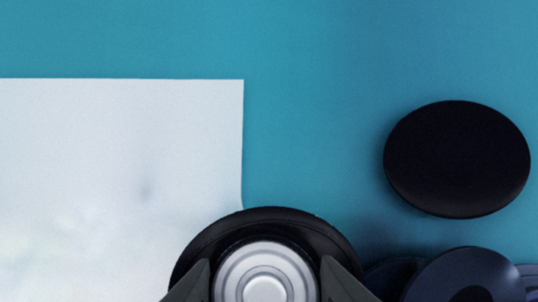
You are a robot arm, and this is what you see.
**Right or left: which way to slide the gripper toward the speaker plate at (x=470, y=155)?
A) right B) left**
A

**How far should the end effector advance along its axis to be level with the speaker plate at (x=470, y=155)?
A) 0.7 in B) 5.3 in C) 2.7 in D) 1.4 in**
C

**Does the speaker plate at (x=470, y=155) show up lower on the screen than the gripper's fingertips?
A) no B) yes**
A

